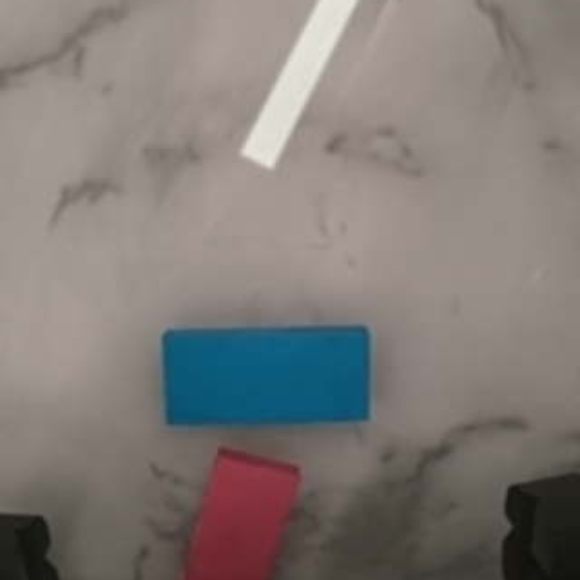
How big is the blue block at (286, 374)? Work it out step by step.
Real size ~ 4.3 cm
Opposite edges: (163, 378), (369, 373)
Apparent size = sqrt((369 - 163)**2 + (378 - 373)**2) = 206 px
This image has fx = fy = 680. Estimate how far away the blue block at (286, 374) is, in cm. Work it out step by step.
Distance = focal length * real size / apparent size = 680 * 4.3 / 206 = 14.2 cm
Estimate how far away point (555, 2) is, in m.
0.140
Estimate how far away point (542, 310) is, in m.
0.145
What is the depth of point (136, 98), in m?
0.141
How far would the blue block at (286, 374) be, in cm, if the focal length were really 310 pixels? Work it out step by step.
Distance = focal length * real size / apparent size = 310 * 4.3 / 206 = 6.5 cm
